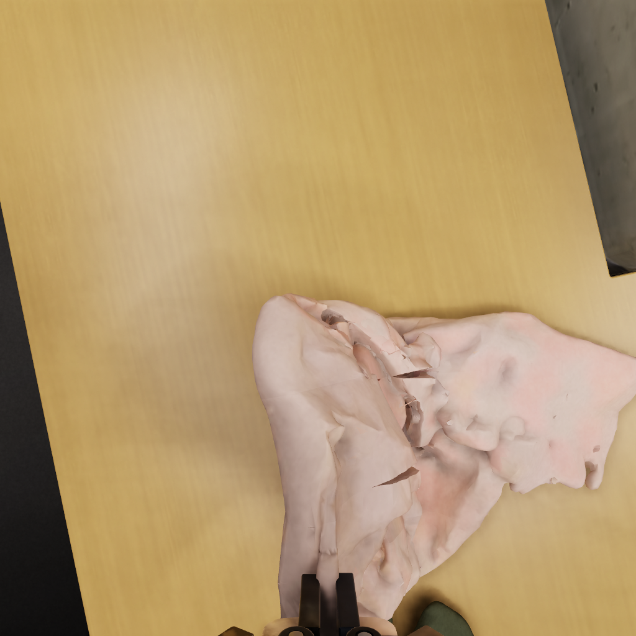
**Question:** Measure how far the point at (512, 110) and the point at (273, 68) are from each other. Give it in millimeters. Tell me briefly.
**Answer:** Around 191mm.

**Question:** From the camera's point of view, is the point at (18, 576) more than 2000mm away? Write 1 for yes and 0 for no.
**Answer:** 0

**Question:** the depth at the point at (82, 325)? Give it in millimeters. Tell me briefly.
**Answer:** Maybe 381mm.

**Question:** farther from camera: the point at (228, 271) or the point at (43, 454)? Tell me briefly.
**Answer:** The point at (43, 454), by depth.

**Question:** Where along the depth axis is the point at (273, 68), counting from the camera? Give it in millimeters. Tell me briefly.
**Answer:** Looks like 390mm.

